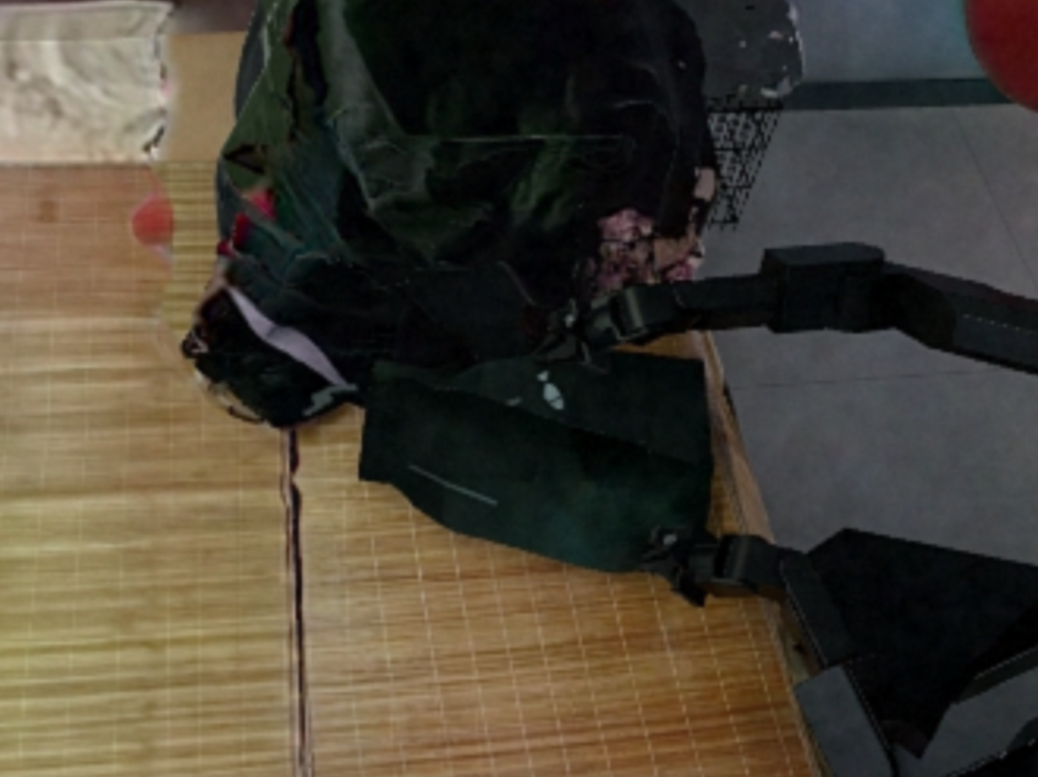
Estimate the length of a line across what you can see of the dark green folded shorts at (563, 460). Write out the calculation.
Real size ≈ 52.0 cm
Endpoints: (359, 460), (713, 460)
Size in pixels = 713 - 359 = 354 px
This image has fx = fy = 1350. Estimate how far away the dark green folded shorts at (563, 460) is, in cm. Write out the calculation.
Distance = focal length × real size / size in pixels = 1350 × 52.0 / 354 = 198.3 cm
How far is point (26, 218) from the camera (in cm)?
219.9
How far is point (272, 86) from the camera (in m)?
2.000
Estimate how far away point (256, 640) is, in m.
1.827
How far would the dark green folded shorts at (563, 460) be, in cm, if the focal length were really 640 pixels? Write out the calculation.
Distance = focal length × real size / size in pixels = 640 × 52.0 / 354 = 94.0 cm
